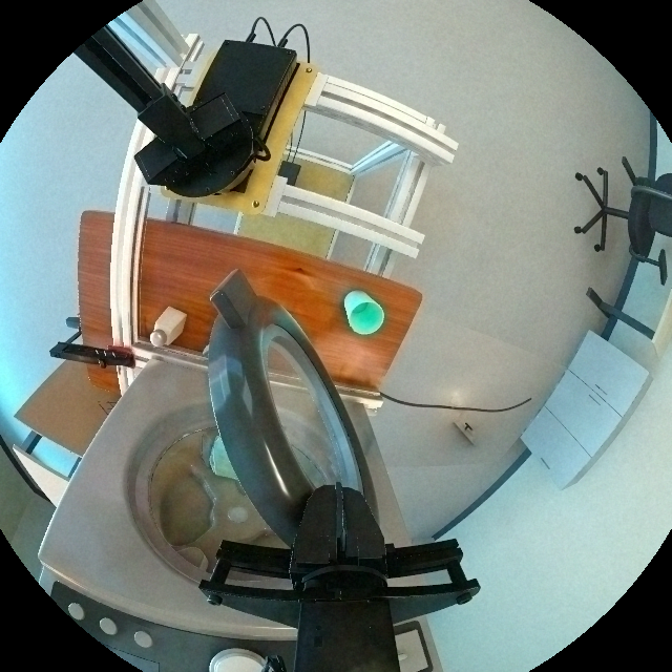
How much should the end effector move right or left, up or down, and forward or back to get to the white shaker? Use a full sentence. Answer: The move that takes the tool tip to the white shaker, in its own frame, is 252 mm left, 78 mm up and 223 mm forward.
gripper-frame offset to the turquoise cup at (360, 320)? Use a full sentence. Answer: Using the gripper's own axes, the move from the fingertips to the turquoise cup at (360, 320) is 34 mm right, 76 mm up and 291 mm forward.
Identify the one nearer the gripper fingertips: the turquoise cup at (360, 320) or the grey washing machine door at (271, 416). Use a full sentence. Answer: Considering the turquoise cup at (360, 320) and the grey washing machine door at (271, 416), the one nearest the gripper tips turns out to be the grey washing machine door.
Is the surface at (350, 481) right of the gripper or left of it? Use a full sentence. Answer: In the photo, the surface at (350, 481) is found to the right of the gripper.
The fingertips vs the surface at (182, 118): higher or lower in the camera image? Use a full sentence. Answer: The fingertips are lower in the camera image.
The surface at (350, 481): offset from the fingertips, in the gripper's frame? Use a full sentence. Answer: The hand-frame displacement from the fingertips to the surface at (350, 481) is 12 mm right, 80 mm down and 120 mm forward.
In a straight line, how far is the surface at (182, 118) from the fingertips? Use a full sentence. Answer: From the fingertips, the distance to the surface at (182, 118) comes to 260 mm.
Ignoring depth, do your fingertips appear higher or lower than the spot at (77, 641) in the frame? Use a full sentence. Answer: The fingertips are higher in the frame.
